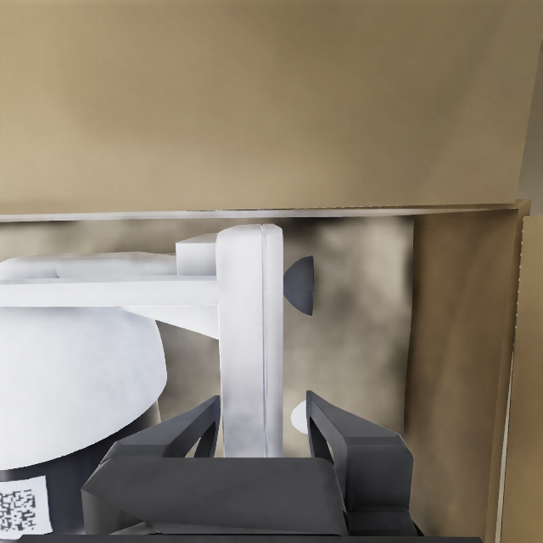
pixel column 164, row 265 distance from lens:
154 mm
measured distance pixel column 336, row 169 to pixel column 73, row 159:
117 mm
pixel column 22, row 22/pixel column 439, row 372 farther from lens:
pixel column 439, row 372
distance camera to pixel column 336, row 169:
131 mm
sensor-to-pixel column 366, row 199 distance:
134 mm
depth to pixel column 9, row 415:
126 mm
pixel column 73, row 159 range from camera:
129 mm
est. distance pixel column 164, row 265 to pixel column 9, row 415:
90 mm
